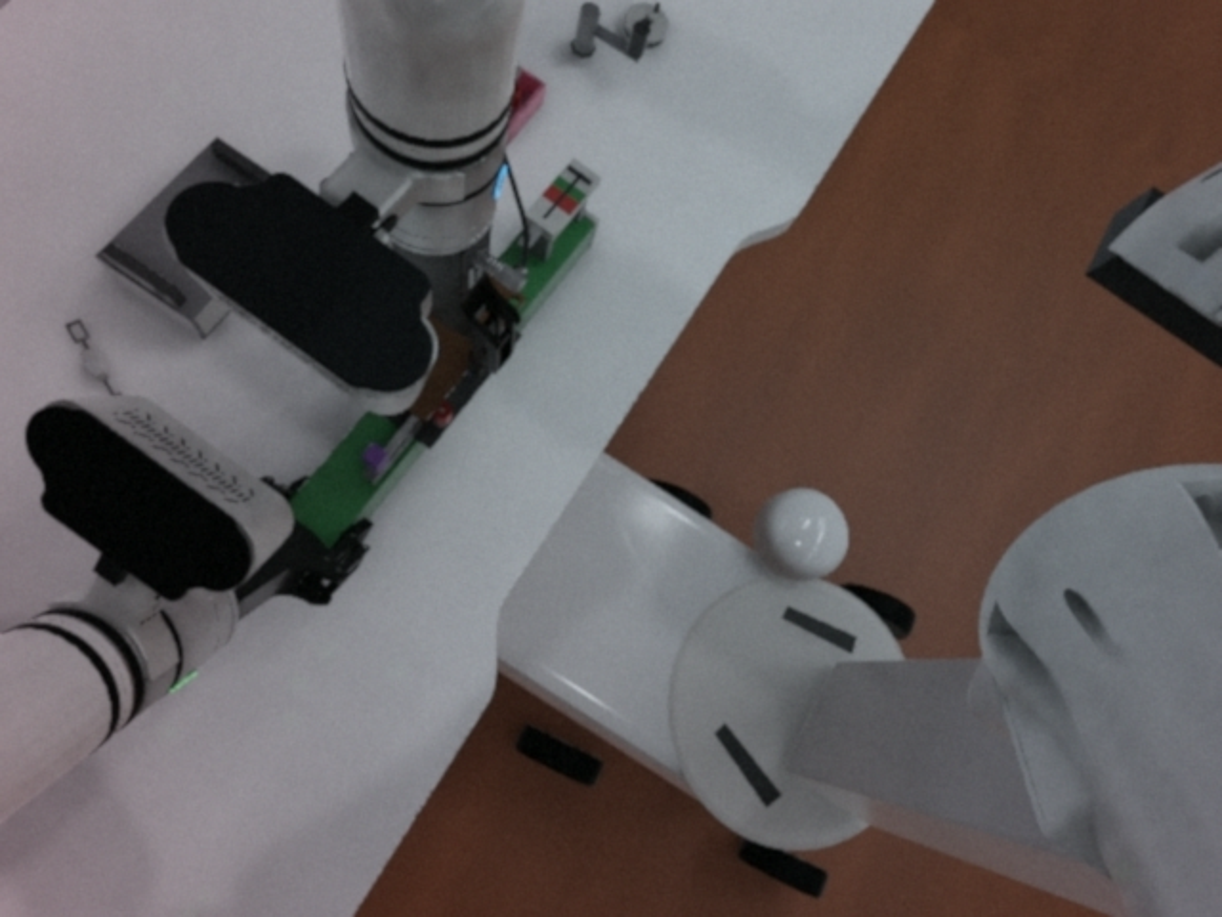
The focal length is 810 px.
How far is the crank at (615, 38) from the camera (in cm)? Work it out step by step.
True size ≈ 6.0 cm
Edge pixels: (576, 27), (645, 47)
Size in pixels = √((645 − 576)² + (47 − 27)²) = 72 px
Distance from the camera = focal length × true size ÷ size in pixels = 810 × 6.0 ÷ 72 = 67.5 cm
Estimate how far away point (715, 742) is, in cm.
98.0
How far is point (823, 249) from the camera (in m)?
1.564
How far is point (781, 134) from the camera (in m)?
0.706
